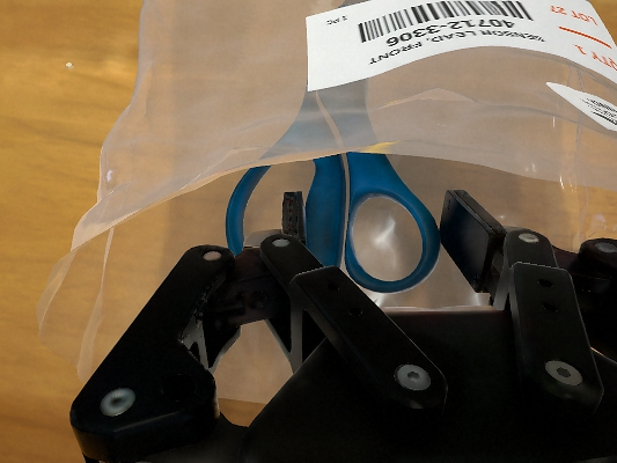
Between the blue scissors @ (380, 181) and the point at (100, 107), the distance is 0.146 meters.
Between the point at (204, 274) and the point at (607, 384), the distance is 0.085 meters.
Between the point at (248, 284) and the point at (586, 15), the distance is 0.140 meters.
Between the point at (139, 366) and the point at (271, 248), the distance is 0.048 meters.
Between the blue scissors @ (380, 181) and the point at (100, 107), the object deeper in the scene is the point at (100, 107).
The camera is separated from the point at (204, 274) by 0.104 meters.
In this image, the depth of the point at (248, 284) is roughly 0.113 meters.
